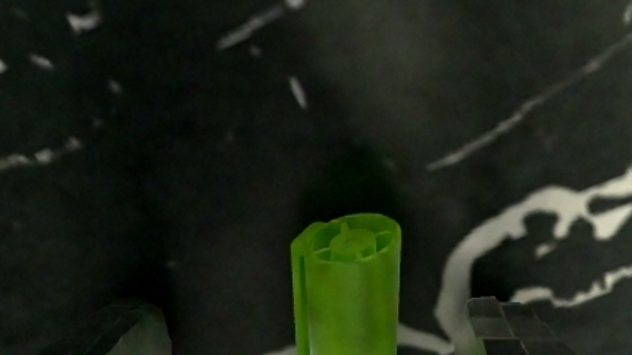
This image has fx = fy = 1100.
[request] How far ahead, along the approach direction, is the point at 607,141 from the gripper fingers? Tell me briefly.
[reply] About 0.010 m along the axis.
[request] does the gripper need to shift left to line up with the point at 607,141
(yes/no)
[reply] no
[request] lateral offset of the point at 71,75 from the gripper fingers? Tell me briefly.
[reply] About 0.029 m to the left.
